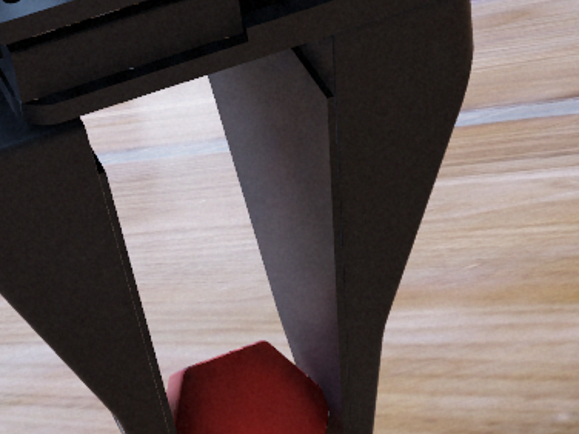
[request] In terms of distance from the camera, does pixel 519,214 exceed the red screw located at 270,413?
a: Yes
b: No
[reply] a
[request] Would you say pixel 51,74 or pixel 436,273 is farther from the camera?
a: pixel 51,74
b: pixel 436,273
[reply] b
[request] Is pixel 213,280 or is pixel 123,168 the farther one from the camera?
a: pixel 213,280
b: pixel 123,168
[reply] b
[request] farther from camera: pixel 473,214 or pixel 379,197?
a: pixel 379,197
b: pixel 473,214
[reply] b
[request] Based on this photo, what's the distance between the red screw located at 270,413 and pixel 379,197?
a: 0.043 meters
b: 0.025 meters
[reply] a
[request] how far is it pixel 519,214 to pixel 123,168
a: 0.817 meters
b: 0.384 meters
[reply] b
